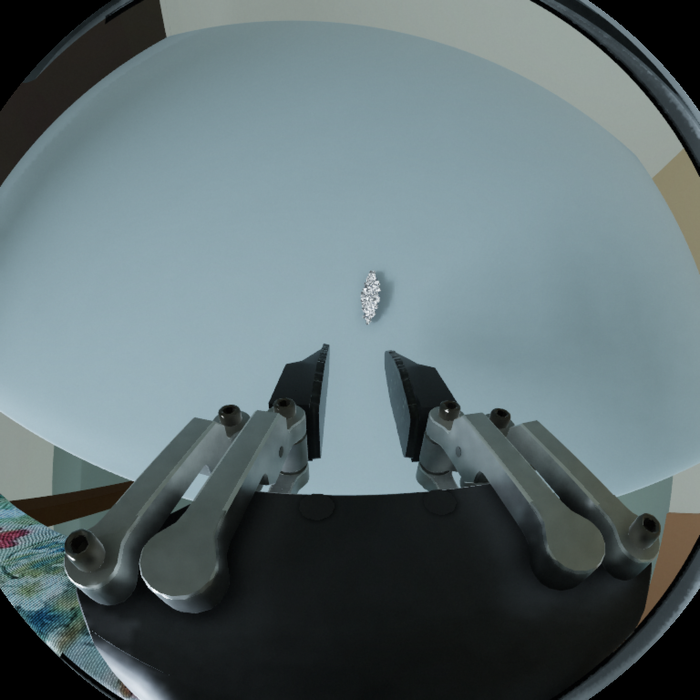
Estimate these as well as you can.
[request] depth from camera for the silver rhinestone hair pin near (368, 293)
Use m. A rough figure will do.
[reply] Roughly 0.21 m from the viewpoint.
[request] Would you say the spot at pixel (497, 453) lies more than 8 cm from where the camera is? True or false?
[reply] False.
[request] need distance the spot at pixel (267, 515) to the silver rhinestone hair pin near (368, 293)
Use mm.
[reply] I'd say 184 mm.
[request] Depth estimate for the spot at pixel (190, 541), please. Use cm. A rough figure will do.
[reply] I'd say 3 cm.
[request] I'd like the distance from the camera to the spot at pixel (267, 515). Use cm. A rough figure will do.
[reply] It's roughly 4 cm from the lens.
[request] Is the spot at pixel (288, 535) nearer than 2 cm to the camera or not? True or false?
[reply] False.
